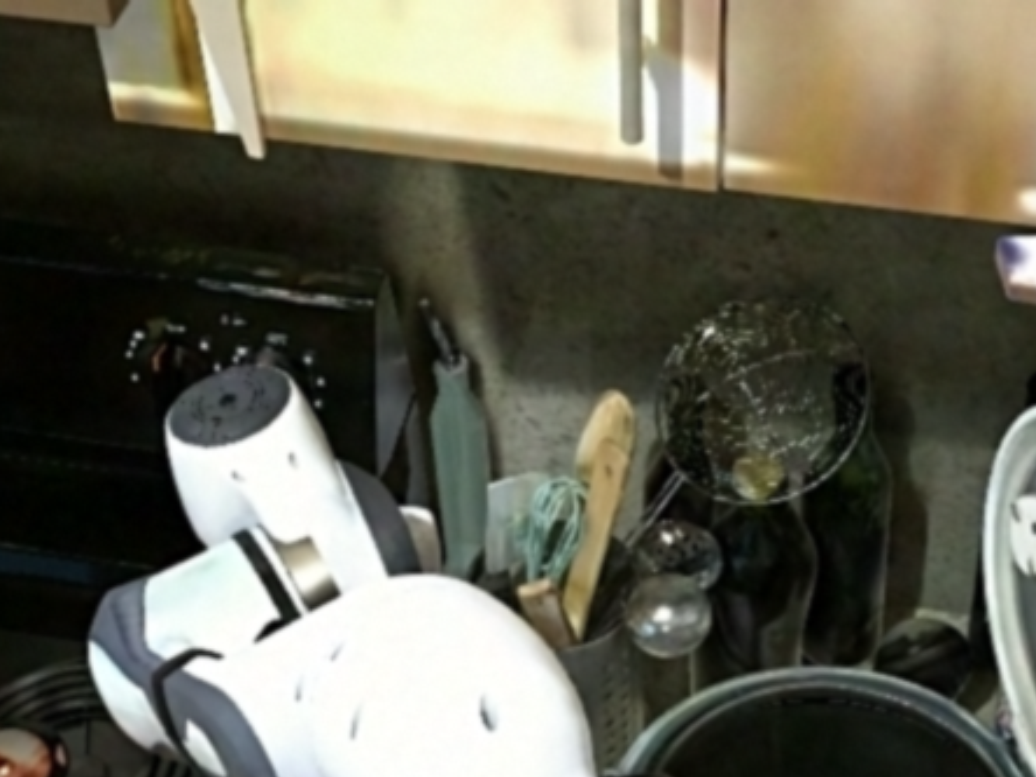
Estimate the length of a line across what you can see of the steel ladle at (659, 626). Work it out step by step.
Actual span ≈ 5.3 cm
Edges: (628, 600), (688, 652)
Span in pixels = √((688 − 628)² + (652 − 600)²) = 79 px
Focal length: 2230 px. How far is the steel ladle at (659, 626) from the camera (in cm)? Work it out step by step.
Depth = focal length × actual span / span in pixels = 2230 × 5.3 / 79 = 149.6 cm
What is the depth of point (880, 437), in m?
1.619
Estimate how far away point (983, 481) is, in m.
1.630
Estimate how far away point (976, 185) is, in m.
1.125
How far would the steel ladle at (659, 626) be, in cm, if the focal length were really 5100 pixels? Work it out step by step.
Depth = focal length × actual span / span in pixels = 5100 × 5.3 / 79 = 342.2 cm
